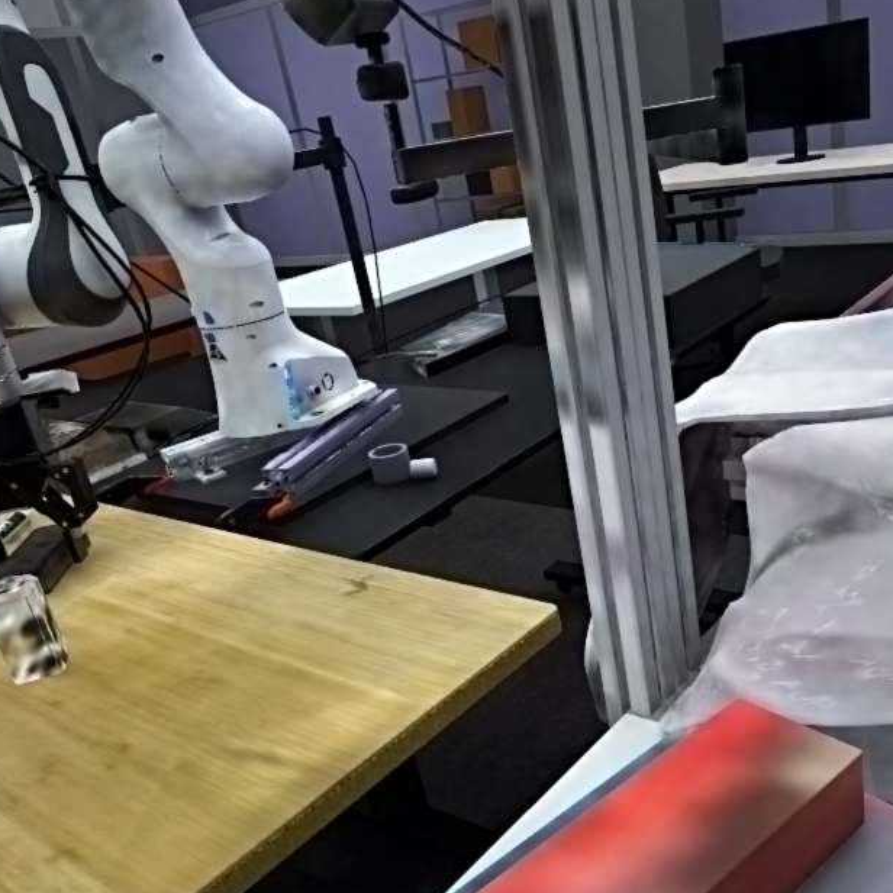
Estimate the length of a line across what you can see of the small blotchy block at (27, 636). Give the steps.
Physical size ≈ 8.6 cm
Opposite edges: (2, 578), (45, 676)
Apparent size = √((45 − 2)² + (676 − 578)²) = 107 px
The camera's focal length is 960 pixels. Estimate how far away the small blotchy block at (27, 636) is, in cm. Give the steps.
Depth = focal length × physical size / apparent size = 960 × 8.6 / 107 = 77.2 cm
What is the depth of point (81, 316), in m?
0.899
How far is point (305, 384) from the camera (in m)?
1.260
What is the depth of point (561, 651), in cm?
216.0
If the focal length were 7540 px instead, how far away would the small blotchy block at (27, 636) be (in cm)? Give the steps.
Depth = focal length × physical size / apparent size = 7540 × 8.6 / 107 = 606.0 cm
